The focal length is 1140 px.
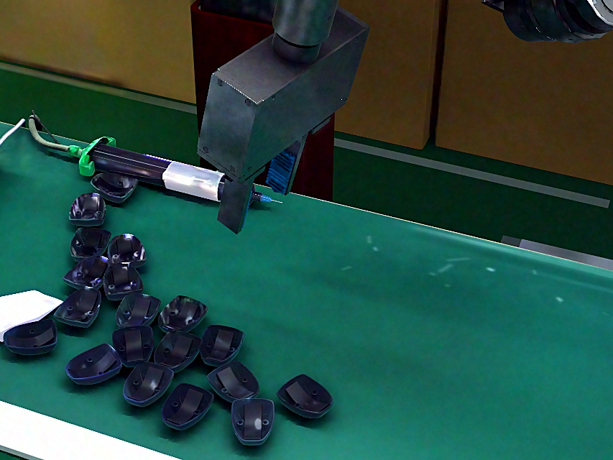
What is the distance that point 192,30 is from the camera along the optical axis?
130.7 centimetres

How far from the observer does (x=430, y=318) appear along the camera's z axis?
1.018 m

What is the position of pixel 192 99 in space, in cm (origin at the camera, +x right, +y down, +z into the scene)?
(-27.1, -30.9, 269.7)

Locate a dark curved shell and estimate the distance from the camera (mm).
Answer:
(91, 242), 1085 mm

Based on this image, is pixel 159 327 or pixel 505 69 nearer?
pixel 159 327

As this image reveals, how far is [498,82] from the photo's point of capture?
2.415 metres

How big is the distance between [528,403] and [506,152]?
162.5 centimetres

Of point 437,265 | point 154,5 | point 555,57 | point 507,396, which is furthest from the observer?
point 154,5

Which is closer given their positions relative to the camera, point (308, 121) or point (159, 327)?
point (308, 121)

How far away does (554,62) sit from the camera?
7.673 feet

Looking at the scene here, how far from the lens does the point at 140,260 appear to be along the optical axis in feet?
3.452

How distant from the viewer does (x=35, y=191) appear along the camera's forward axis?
1.161m

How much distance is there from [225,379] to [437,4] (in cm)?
156.8

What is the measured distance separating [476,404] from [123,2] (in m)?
1.881

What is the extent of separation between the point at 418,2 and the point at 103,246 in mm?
1413

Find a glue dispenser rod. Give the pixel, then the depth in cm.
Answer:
(92, 155), 117.1 cm

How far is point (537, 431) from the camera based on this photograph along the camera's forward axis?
2.997ft

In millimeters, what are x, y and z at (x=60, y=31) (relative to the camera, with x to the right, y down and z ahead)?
(-589, -475, 2726)

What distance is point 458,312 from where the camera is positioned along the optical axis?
1.024m
